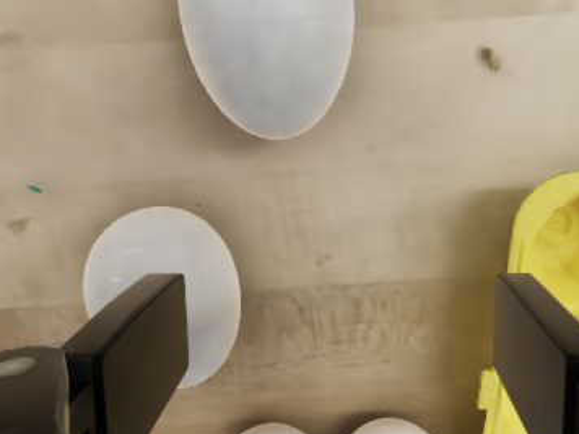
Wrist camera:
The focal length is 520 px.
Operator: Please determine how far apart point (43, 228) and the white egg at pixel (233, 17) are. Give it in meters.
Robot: 0.117 m
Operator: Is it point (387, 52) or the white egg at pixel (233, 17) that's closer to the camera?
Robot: the white egg at pixel (233, 17)
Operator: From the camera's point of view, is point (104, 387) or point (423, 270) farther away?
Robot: point (423, 270)
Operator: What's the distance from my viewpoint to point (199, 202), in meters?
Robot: 0.187 m
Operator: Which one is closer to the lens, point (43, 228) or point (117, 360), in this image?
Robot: point (117, 360)
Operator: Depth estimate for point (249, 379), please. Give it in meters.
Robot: 0.217 m
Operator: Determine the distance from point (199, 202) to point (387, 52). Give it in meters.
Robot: 0.082 m
